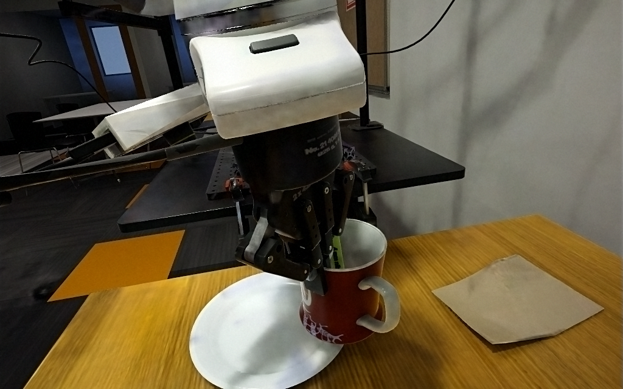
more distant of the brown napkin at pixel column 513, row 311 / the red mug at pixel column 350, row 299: The brown napkin
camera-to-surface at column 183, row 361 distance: 35.7 centimeters
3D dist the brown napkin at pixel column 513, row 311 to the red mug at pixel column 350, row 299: 21.7 centimeters
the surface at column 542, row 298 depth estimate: 38.9 centimeters
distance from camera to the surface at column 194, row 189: 60.9 centimeters
